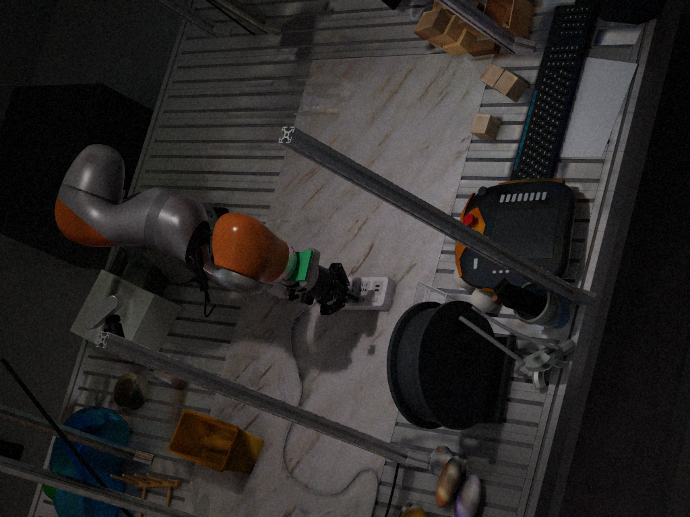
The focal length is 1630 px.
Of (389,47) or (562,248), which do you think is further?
(389,47)

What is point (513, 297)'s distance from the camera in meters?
3.296

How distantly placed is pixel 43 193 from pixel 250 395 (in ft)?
7.542

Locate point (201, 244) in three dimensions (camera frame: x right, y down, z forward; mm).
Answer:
(-311, -30, 3528)

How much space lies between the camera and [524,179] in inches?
138.47

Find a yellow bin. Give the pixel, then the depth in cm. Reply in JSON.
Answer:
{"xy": [226, 450], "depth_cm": 390.1}

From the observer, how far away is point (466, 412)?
336.6cm

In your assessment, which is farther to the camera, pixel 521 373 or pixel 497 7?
pixel 497 7

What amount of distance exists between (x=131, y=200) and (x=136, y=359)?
682 millimetres

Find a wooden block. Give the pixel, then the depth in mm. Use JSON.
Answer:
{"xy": [483, 122], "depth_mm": 3686}

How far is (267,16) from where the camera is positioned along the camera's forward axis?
4.412 metres

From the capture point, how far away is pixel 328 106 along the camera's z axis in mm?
4121

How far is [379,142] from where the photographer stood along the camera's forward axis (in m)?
3.954

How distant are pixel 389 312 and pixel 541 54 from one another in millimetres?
684

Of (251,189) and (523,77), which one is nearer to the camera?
(523,77)

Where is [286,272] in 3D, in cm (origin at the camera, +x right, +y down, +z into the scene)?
(-12.7, 3.2, 355.5)

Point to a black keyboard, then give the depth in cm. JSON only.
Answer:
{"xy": [542, 128], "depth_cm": 358.7}

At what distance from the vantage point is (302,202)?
4066 mm

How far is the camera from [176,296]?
4.269 meters

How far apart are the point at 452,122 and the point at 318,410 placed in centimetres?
74.4
